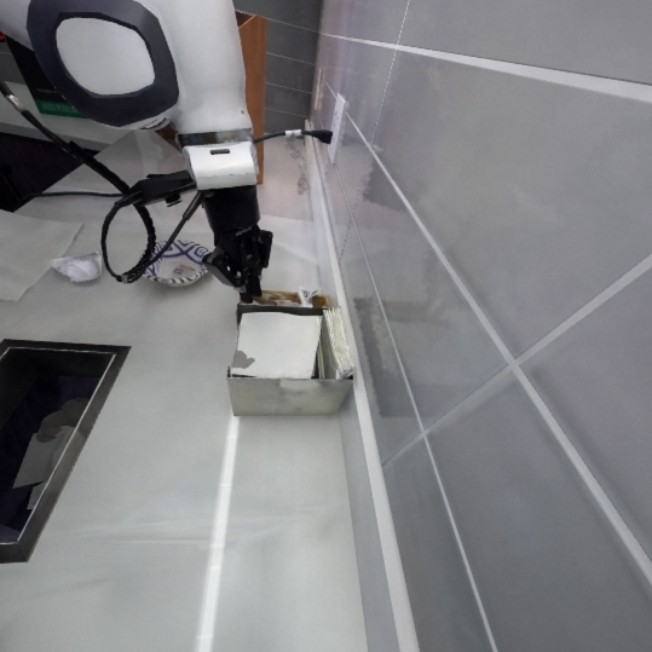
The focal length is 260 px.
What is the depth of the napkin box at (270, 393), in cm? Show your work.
True size ≈ 16.3 cm
Edge pixels: (228, 390), (342, 399)
Apparent size = √((342 − 228)² + (399 − 390)²) = 114 px
Distance from the camera = focal length × true size ÷ apparent size = 260 × 16.3 ÷ 114 = 37.2 cm
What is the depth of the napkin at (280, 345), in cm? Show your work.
True size ≈ 11.3 cm
Edge pixels: (238, 342), (316, 348)
Apparent size = √((316 − 238)² + (348 − 342)²) = 78 px
Distance from the camera = focal length × true size ÷ apparent size = 260 × 11.3 ÷ 78 = 37.7 cm
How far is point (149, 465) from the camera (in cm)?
34.8
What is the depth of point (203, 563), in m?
0.296
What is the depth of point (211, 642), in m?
0.260
